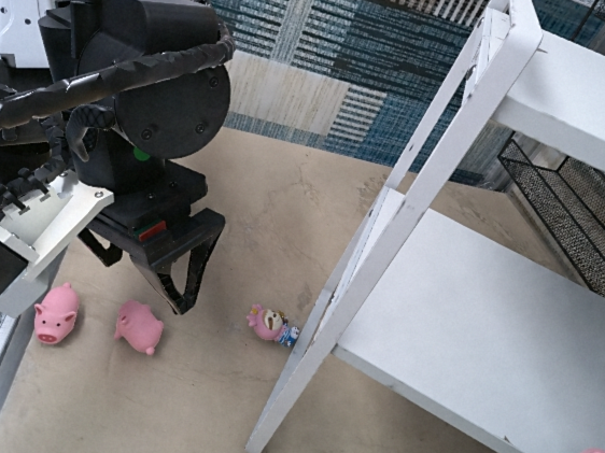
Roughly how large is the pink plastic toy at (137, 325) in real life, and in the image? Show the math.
True size ≈ 4.0 cm
Endpoints: (117, 318), (160, 334)
Apparent size = √((160 − 117)² + (334 − 318)²) = 46 px
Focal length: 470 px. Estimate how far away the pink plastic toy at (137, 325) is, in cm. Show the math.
Distance = focal length × true size ÷ apparent size = 470 × 4.0 ÷ 46 = 40.9 cm
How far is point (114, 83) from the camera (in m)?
0.173
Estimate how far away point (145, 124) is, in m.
0.210
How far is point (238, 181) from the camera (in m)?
0.651
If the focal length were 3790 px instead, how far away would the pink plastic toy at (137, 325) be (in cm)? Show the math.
Distance = focal length × true size ÷ apparent size = 3790 × 4.0 ÷ 46 = 329.6 cm
